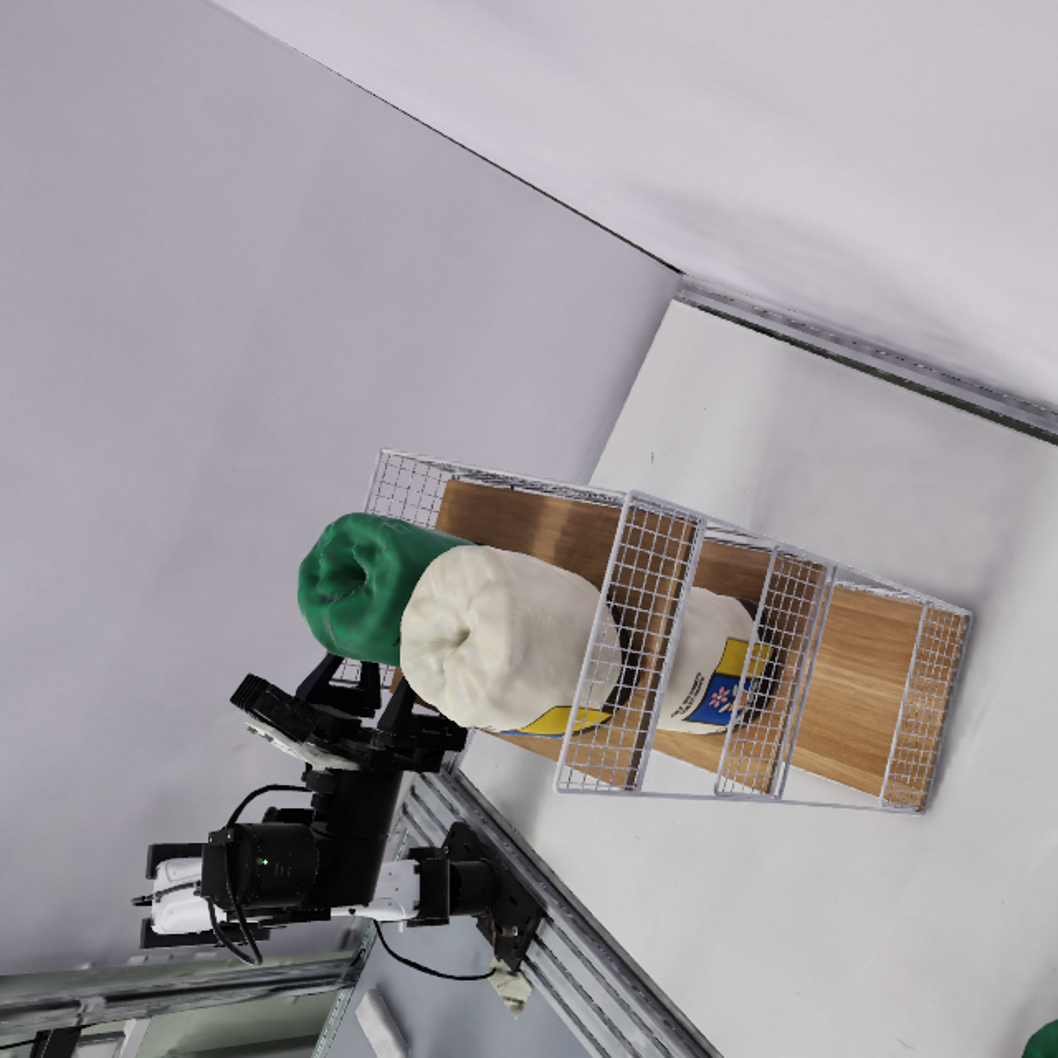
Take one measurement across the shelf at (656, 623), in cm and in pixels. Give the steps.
Actual span ≈ 19.9 cm
Endpoints: (628, 796), (677, 504)
Span in the image = sqrt((677 - 628)^2 + (796 - 504)^2) = 296 px
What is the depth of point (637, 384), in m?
1.423
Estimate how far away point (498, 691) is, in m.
0.666
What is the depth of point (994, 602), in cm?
102.6
